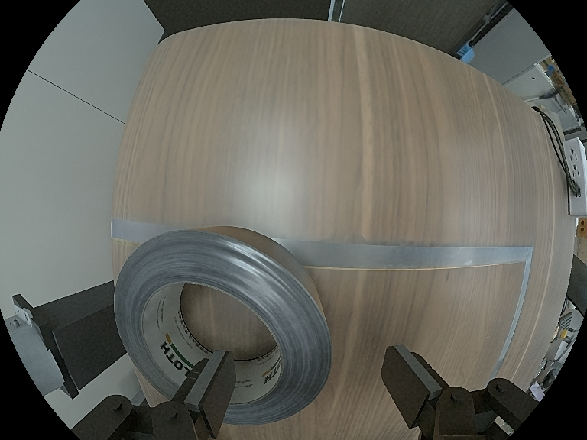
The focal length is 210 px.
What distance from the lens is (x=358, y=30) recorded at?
0.140 meters

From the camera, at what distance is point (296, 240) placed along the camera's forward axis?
0.464 feet

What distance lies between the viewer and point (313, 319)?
9.0 centimetres

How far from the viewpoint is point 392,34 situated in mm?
139

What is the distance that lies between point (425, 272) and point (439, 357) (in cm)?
10.2

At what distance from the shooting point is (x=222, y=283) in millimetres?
90

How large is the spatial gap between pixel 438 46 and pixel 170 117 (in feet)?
6.063

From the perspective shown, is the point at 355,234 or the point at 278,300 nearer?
the point at 278,300

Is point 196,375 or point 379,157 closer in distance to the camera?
point 196,375

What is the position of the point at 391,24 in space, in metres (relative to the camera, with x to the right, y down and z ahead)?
(0.655, -1.303, 0.866)

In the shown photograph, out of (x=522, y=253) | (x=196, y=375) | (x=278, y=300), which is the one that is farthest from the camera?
(x=522, y=253)

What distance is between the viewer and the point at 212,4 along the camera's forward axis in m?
0.770

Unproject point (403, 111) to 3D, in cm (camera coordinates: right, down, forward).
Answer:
(9.0, -8.9, 14.0)

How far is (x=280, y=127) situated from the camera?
14.1cm

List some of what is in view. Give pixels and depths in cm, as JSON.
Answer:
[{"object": "grey tape roll", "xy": [160, 350], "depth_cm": 10.1}]

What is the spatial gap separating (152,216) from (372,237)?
0.169 meters

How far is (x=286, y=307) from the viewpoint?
0.295 ft

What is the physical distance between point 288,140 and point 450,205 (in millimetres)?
140
